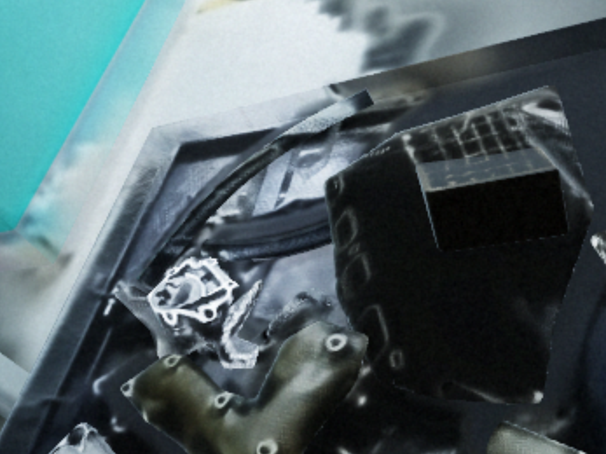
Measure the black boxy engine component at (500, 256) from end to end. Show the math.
True span ≈ 21.4 cm
Edge pixels: (340, 306), (588, 230)
Apparent span = √((588 - 340)² + (306 - 230)²) = 259 px
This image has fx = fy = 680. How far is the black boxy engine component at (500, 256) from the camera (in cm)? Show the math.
Distance from the camera = focal length × true span / apparent span = 680 × 21.4 / 259 = 56.2 cm
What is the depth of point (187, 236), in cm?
78.8
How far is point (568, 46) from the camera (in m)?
0.758
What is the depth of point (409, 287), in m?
0.565
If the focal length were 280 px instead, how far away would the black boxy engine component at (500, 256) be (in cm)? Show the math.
Distance from the camera = focal length × true span / apparent span = 280 × 21.4 / 259 = 23.1 cm
